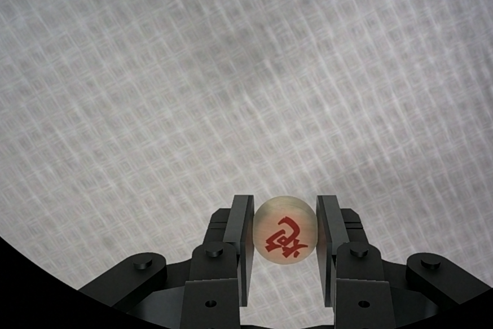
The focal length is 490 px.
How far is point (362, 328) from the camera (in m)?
0.10
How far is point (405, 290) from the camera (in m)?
0.13
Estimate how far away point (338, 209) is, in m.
0.16
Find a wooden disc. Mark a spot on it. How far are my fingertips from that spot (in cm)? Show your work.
Where the fingertips would meet: pixel (285, 227), depth ≈ 17.4 cm
Wooden disc: pixel (289, 224), depth ≈ 17.1 cm
Forward = object depth - fingertip depth = 17.1 - 17.4 = -0.3 cm
Right of the fingertips ≈ 0.1 cm
Down from the fingertips ≈ -0.1 cm
Straight-line distance = √(forward² + right² + down²) = √((-0.3)² + 0.1² + (-0.1)²) = 0.3 cm
